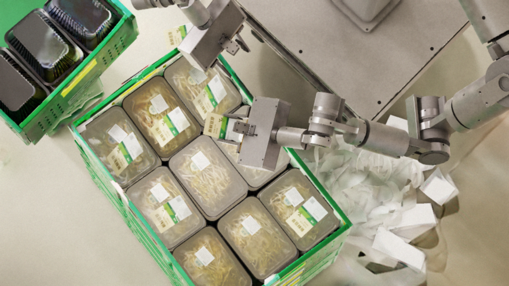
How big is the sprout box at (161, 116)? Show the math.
Actual span ≈ 18.4 cm
Edges: (139, 86), (183, 146)
Span in pixels = √((183 − 139)² + (146 − 86)²) = 74 px
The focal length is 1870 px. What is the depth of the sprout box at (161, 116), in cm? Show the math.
Depth = focal length × actual span ÷ span in pixels = 1870 × 18.4 ÷ 74 = 465.0 cm
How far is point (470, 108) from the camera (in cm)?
424.2
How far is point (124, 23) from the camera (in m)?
4.51
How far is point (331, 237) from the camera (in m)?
4.42
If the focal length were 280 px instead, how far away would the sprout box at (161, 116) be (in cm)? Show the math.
Depth = focal length × actual span ÷ span in pixels = 280 × 18.4 ÷ 74 = 69.6 cm
